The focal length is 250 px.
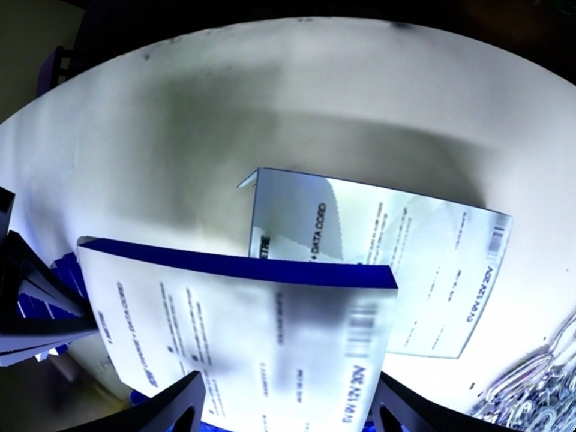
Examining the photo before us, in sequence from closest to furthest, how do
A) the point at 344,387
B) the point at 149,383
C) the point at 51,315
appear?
1. the point at 344,387
2. the point at 149,383
3. the point at 51,315

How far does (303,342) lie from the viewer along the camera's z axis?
2.97 inches

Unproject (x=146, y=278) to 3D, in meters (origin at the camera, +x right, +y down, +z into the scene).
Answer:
(-0.058, 0.026, 0.088)

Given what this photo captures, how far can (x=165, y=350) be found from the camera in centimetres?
9.4

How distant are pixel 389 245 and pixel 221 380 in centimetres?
10.5

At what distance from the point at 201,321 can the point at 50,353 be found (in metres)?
0.376

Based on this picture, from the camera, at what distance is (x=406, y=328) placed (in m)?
0.127

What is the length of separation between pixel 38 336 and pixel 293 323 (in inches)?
4.89

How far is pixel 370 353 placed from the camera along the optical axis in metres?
0.071

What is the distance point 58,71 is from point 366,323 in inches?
61.29

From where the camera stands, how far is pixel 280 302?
75 mm

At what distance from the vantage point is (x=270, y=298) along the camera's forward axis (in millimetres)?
75

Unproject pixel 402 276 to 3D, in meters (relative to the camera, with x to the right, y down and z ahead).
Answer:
(0.062, 0.033, 0.123)

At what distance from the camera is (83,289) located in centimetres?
26.3

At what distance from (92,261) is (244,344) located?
8.9 cm

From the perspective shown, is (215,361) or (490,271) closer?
(215,361)

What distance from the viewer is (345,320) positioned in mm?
71

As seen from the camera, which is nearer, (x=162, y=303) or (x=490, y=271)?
(x=162, y=303)

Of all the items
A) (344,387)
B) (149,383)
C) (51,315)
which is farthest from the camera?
(51,315)

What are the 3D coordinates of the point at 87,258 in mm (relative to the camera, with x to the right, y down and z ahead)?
(-104, 23, 99)

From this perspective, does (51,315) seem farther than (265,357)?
Yes

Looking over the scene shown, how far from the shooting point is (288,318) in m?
0.075
